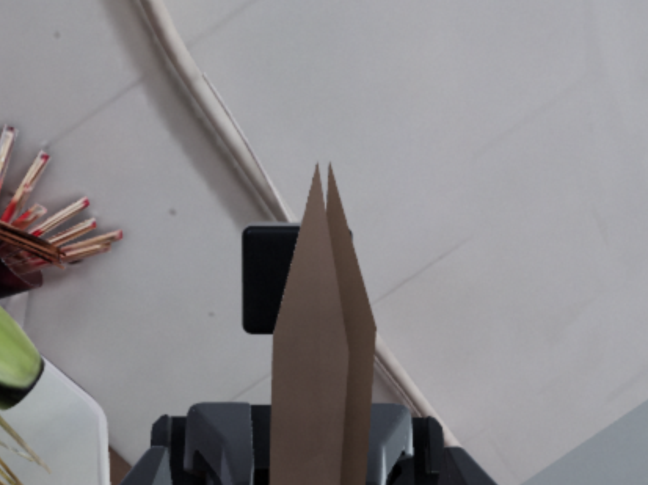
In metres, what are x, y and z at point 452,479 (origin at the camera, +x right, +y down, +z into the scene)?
(0.021, 0.040, 0.117)

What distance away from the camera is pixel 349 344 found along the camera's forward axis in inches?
5.86

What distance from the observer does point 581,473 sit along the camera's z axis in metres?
1.18

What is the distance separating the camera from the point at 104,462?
21.45 inches

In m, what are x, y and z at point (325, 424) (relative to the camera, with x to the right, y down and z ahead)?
(0.000, 0.039, 0.148)

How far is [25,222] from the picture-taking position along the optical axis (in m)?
0.69

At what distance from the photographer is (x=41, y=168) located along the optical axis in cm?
73.3

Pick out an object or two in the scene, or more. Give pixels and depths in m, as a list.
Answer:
- chopsticks (29,178): 0.723 m
- scissors (333,477): 0.149 m

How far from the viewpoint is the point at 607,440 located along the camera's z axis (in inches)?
45.91

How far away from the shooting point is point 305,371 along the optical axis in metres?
0.15

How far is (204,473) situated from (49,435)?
1.454 ft

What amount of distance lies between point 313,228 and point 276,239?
0.12 metres

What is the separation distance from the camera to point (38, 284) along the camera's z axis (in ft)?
2.41

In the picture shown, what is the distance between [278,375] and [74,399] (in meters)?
0.50
